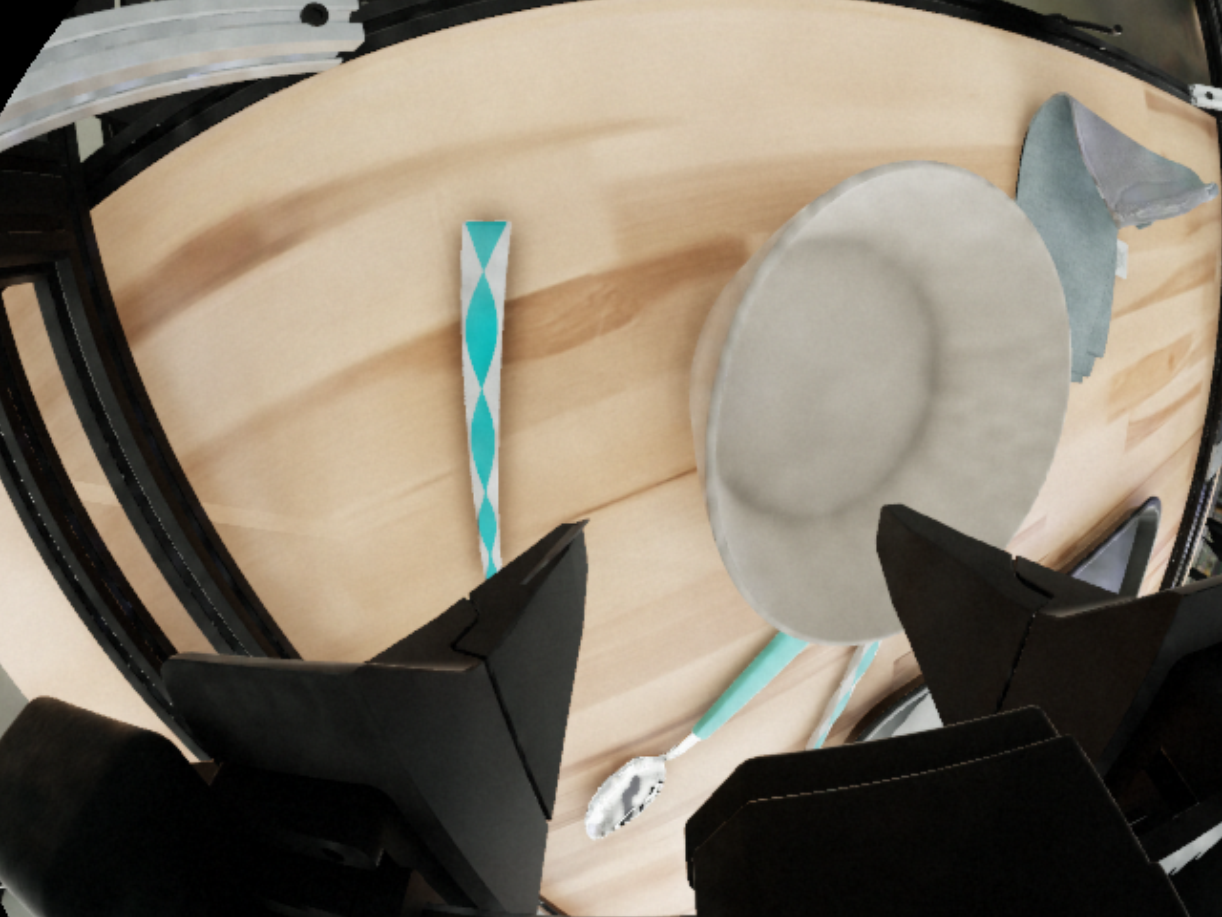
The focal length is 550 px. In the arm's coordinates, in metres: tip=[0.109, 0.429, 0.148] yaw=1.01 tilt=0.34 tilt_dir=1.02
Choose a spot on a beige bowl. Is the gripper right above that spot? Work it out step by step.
Beige bowl: pixel (814, 436)
Going straight down, the gripper lands at: (611, 417)
Error right in the image: about 0.082 m
Error up in the image: about -0.020 m
Image right, in the arm's axes = (cos(yaw), sin(yaw)) = (cos(1.01), sin(1.01)) = (0.532, 0.847)
Image up, in the arm's axes = (-sin(yaw), cos(yaw)) = (-0.847, 0.532)
Move = error right * image right + error up * image up = 0.082 * (0.532, 0.847) + (-0.020) * (-0.847, 0.532) = (0.061, 0.059) m
Goal = tip + move = (0.109, 0.429) + (0.061, 0.059) = (0.170, 0.488) m
Length of the move = sqrt(0.061^2 + 0.059^2) = 0.085 m
Lined up (within 0.02 m)? 0.085 >= 0.02, so no
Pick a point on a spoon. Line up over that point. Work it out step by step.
Spoon: pixel (621, 791)
Going straight down, the gripper lands at: (611, 417)
Error right in the image: about -0.024 m
Error up in the image: about -0.203 m
Image right, in the arm's axes = (cos(yaw), sin(yaw)) = (cos(1.01), sin(1.01)) = (0.532, 0.847)
Image up, in the arm's axes = (-sin(yaw), cos(yaw)) = (-0.847, 0.532)
Move = error right * image right + error up * image up = -0.024 * (0.532, 0.847) + (-0.203) * (-0.847, 0.532) = (0.159, -0.128) m
Goal = tip + move = (0.109, 0.429) + (0.159, -0.128) = (0.268, 0.301) m
Length of the move = sqrt(0.159^2 + (-0.128)^2) = 0.204 m
Lined up to begin with (within 0.02 m)? 0.204 >= 0.02, so no
